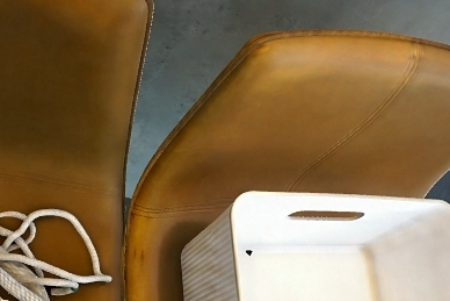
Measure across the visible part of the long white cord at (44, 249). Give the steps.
Actual size ~ 9.0 cm
Opposite edges: (37, 210), (53, 294)
Apparent size = sqrt((53 - 37)**2 + (294 - 210)**2) = 86 px
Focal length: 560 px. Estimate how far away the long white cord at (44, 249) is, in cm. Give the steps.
Distance = focal length * actual size / apparent size = 560 * 9.0 / 86 = 58.6 cm
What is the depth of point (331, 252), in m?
0.741
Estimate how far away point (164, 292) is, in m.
0.641
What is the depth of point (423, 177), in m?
0.705
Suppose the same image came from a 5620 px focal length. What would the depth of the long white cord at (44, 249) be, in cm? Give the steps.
Distance = focal length * actual size / apparent size = 5620 * 9.0 / 86 = 588.1 cm
